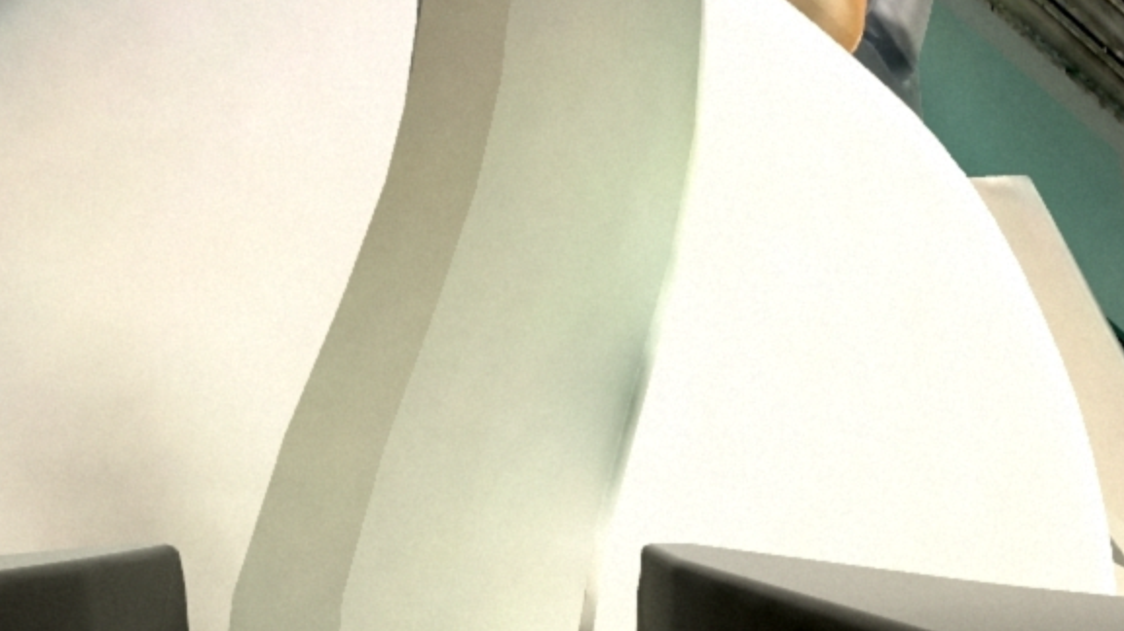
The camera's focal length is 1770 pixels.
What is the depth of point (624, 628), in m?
0.167
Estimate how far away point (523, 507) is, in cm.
7.7
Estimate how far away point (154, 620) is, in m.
0.070
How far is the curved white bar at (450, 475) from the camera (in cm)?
7.7
